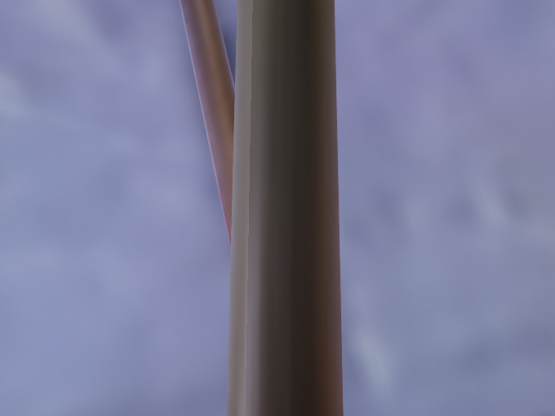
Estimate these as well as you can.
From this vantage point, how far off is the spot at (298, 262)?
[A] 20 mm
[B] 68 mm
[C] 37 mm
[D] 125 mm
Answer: [B]
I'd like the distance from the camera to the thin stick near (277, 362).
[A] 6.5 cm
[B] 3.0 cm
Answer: [A]
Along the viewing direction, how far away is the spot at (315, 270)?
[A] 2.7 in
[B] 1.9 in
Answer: [A]
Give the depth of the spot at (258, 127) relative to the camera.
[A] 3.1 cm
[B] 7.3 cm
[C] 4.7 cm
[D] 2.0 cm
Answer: [B]
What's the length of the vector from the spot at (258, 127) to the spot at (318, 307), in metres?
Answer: 0.015 m
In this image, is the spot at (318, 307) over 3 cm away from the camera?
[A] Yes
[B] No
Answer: [A]
